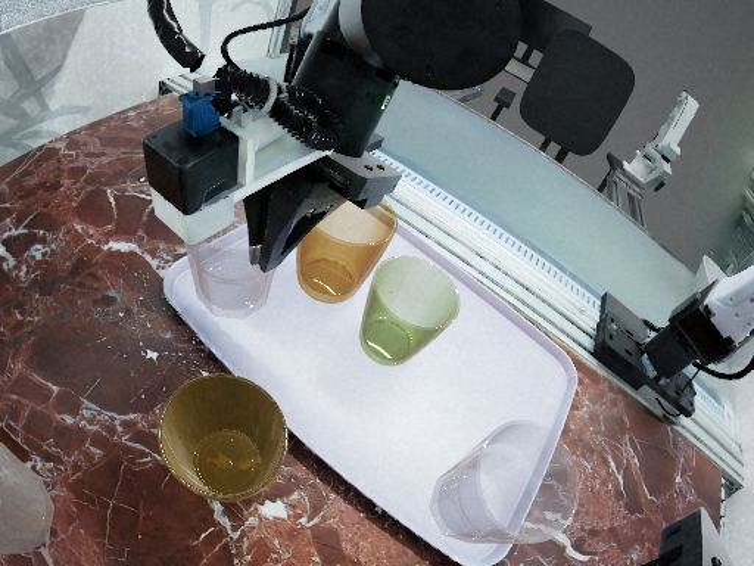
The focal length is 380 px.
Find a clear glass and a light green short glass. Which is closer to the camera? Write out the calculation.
Clear glass: at (517, 498), depth ≈ 25.3 cm
Light green short glass: at (424, 299), depth ≈ 34.0 cm
Depths: 25.3 < 34.0
Closer: clear glass
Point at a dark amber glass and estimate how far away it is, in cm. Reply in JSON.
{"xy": [201, 448], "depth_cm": 23.7}
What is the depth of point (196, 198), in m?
0.14
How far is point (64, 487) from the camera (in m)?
0.18
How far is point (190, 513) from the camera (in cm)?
21.0
